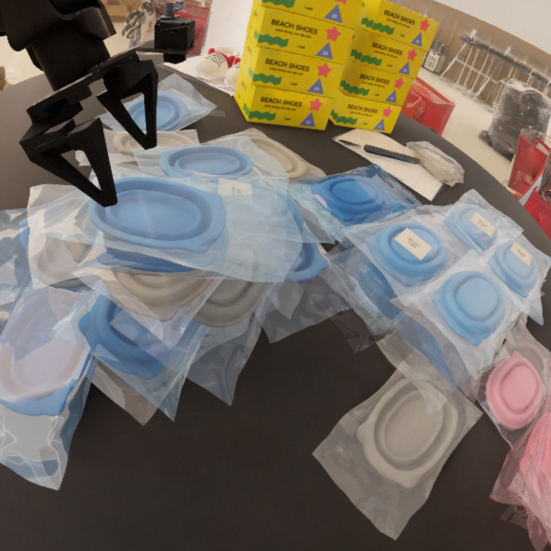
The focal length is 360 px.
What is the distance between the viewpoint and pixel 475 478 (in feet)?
1.085

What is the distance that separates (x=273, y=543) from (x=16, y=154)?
622 millimetres

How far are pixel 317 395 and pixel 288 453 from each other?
7.1 cm

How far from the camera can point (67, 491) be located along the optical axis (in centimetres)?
22.9

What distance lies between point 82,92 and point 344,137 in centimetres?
70.4

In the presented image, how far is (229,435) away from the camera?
311 millimetres

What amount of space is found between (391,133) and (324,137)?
10.58 inches

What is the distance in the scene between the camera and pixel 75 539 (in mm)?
207

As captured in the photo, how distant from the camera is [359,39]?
697 millimetres

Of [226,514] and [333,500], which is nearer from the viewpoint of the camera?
[226,514]

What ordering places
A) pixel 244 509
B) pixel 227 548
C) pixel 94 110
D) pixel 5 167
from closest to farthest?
pixel 227 548
pixel 244 509
pixel 5 167
pixel 94 110

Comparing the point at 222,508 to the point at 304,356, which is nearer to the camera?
the point at 222,508

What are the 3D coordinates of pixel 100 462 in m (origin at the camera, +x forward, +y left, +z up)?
(0.257, 0.137, -0.166)

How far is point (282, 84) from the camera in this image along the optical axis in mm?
681

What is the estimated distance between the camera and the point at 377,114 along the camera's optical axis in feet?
2.792

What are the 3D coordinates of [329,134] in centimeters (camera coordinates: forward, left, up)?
(79.5, -13.3, 32.3)

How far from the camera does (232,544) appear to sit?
0.246 metres
